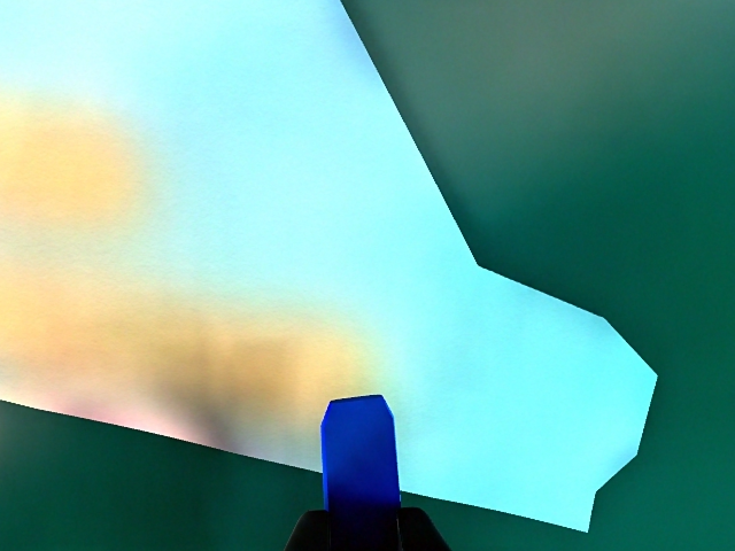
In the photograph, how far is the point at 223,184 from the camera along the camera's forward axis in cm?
11.3

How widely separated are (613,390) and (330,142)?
5.3 centimetres

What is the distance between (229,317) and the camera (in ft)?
0.39

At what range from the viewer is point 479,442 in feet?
0.42

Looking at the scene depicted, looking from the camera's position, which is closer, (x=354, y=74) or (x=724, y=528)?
(x=354, y=74)

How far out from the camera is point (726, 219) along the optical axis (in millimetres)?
124

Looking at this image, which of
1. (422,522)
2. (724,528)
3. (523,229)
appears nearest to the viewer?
(422,522)

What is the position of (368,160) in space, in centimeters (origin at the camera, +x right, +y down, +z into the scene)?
(0.0, -1.4, 11.4)

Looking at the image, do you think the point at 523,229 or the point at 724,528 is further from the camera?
the point at 724,528

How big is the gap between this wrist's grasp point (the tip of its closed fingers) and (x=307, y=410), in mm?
23

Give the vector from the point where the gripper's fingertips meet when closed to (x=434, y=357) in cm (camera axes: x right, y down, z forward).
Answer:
(1.0, -2.1, 1.6)

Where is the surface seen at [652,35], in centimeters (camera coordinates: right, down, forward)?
(3.5, -3.0, 11.4)

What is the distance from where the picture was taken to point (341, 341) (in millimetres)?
122

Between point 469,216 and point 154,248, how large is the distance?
0.134 ft

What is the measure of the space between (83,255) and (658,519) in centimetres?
9.3

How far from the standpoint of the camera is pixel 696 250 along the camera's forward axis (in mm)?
125

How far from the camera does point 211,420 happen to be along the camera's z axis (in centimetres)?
12.4

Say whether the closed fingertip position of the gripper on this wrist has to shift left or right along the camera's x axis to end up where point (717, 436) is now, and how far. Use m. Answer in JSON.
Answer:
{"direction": "right", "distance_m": 0.052}

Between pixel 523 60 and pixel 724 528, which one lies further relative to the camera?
pixel 724 528

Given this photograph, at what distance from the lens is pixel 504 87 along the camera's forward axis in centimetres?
11.4

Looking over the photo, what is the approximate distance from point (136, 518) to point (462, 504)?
4.8cm

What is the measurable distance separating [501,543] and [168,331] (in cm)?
6.0

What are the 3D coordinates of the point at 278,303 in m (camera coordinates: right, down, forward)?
(-0.012, 0.004, 0.119)

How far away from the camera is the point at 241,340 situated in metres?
0.12

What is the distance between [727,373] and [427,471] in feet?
0.15

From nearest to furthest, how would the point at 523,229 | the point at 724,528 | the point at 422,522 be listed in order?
the point at 422,522 < the point at 523,229 < the point at 724,528
